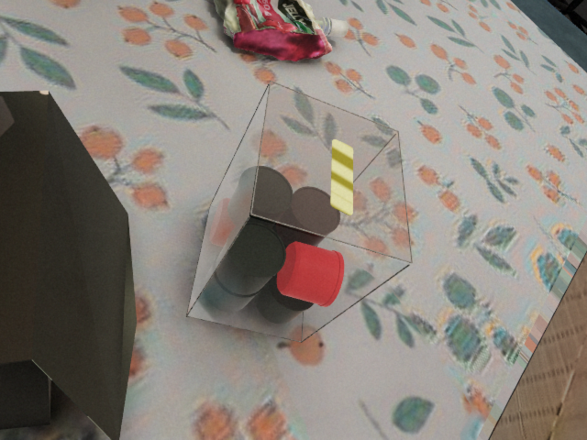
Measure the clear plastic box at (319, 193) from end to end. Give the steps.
Physical span ≈ 13.4 cm
Edges: (287, 339), (339, 108)
Apparent span = sqrt((339 - 287)^2 + (339 - 108)^2) = 237 px
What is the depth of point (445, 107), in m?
0.489
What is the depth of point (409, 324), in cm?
31.4
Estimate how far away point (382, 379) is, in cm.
28.2
